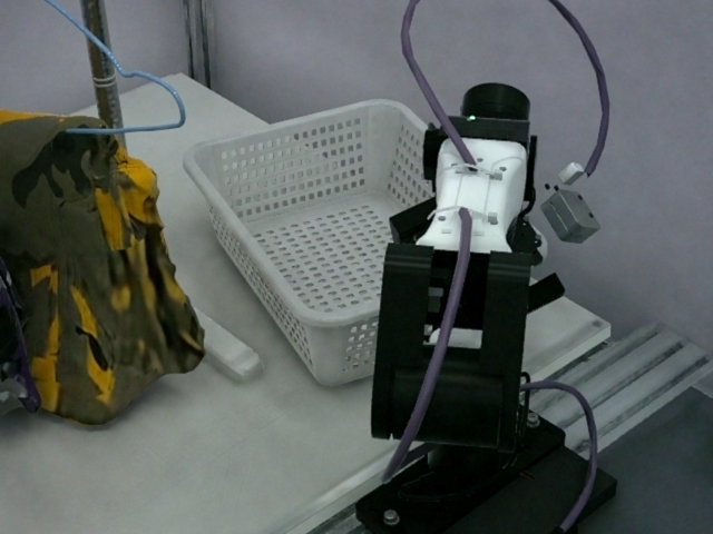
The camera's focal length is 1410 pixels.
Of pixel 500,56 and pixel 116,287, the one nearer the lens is pixel 116,287.
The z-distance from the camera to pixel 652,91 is 130 cm.
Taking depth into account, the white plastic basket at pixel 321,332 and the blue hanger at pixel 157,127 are 29 cm apart.
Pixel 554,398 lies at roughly 133 cm from the camera.
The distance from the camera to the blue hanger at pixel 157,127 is 106 cm.
